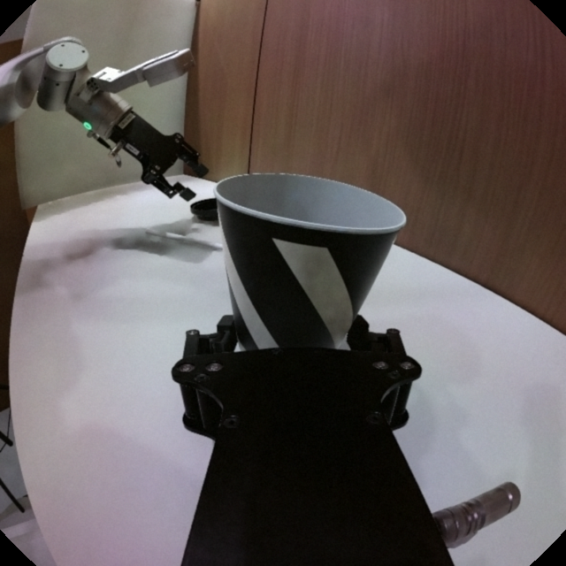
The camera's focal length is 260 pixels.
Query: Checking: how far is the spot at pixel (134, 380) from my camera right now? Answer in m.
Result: 0.140 m
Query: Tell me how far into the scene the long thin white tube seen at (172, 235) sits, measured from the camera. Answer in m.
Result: 0.321 m
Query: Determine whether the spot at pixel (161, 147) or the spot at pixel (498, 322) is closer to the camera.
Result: the spot at pixel (498, 322)
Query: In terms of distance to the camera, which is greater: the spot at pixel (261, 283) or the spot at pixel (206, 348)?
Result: the spot at pixel (206, 348)
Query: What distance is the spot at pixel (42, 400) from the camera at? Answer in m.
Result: 0.105 m
